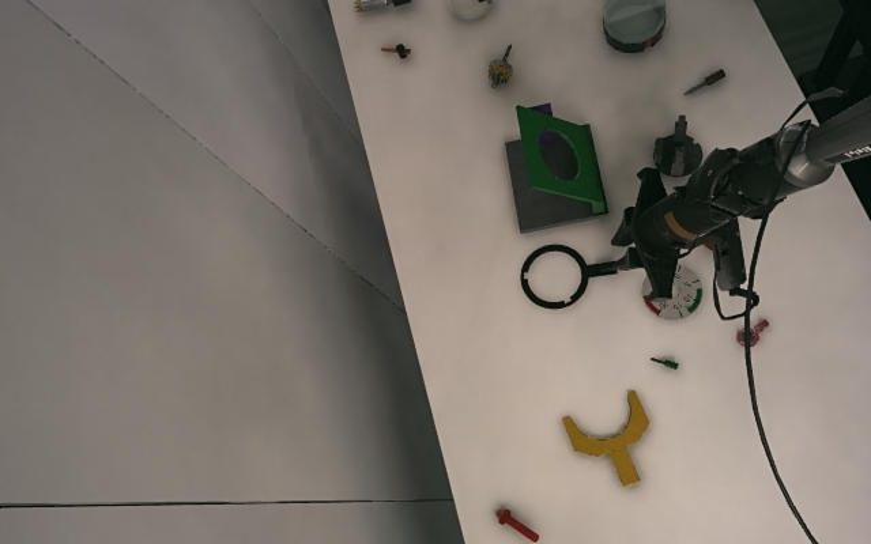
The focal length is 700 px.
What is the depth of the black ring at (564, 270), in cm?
98.2
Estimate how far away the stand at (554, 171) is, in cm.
95.6
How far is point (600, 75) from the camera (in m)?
1.036
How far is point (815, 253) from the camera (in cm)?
88.8
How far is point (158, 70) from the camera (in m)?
0.731
